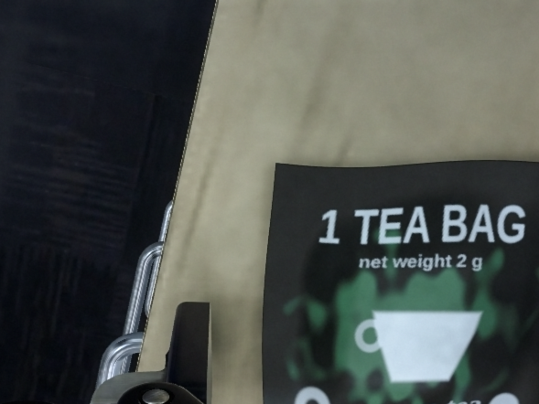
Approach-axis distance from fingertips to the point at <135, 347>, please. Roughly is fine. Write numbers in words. Eleven centimetres.
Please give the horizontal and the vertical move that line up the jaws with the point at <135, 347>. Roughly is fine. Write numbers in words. Eight centimetres left, six centimetres down.
